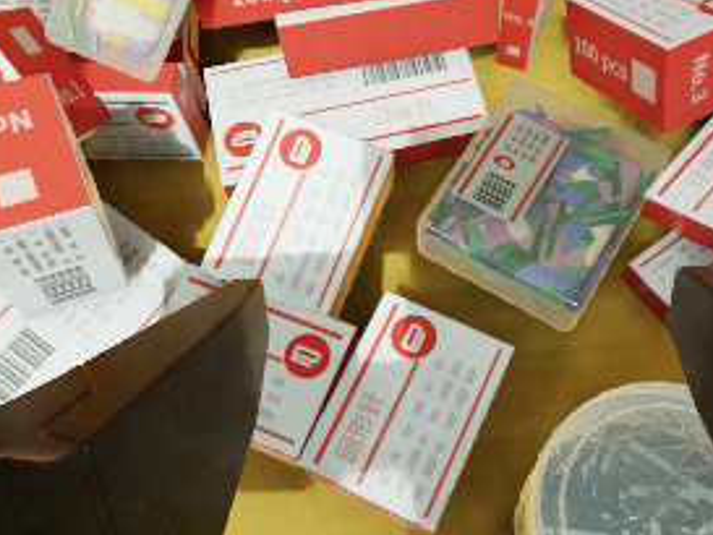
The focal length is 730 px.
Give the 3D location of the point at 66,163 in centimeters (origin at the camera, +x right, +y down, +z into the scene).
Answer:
(-6.6, -2.4, 16.9)

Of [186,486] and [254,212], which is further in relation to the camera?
[254,212]

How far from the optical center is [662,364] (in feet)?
0.699

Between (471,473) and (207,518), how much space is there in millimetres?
133

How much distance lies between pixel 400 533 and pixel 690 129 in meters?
0.165

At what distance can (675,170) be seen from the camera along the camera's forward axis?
0.712ft

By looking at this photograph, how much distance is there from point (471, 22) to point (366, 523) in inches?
6.31

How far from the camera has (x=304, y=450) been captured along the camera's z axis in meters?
0.183

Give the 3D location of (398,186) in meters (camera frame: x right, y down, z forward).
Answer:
(0.014, -0.027, 0.245)

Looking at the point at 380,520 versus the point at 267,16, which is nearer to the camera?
the point at 380,520

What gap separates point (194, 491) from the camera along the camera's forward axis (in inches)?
3.20

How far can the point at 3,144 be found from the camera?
0.555 feet

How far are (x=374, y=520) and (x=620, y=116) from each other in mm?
158

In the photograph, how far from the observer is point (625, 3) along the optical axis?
225 millimetres

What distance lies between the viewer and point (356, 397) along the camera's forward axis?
187 millimetres

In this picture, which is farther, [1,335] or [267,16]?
[267,16]

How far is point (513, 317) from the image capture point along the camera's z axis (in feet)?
0.731

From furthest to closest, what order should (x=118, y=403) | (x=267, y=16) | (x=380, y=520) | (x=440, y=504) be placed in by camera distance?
(x=267, y=16)
(x=380, y=520)
(x=440, y=504)
(x=118, y=403)

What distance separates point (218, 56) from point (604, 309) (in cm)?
16.5

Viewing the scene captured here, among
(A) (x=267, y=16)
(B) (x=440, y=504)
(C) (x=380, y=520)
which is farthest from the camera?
(A) (x=267, y=16)

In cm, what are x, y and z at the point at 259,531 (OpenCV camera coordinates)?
(-2.7, 7.4, 20.4)

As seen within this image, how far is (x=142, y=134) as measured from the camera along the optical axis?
24.3 centimetres
